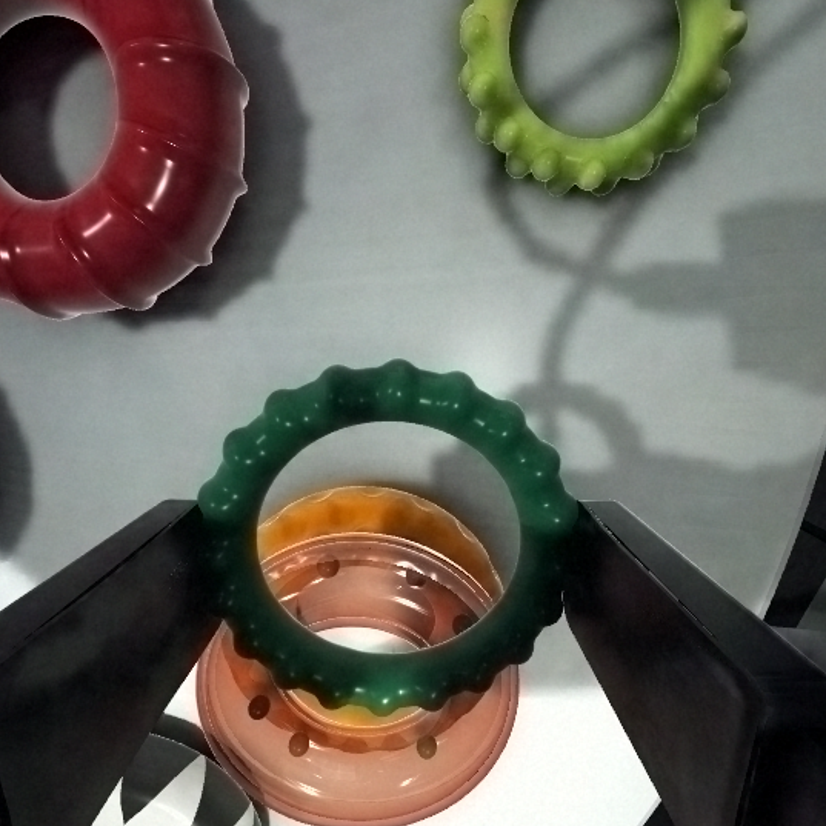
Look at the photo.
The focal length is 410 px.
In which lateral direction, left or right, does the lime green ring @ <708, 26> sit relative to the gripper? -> right
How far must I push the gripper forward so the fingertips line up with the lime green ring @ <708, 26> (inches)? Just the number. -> 1.9
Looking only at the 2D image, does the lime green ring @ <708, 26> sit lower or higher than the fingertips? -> higher
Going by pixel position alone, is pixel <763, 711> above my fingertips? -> no
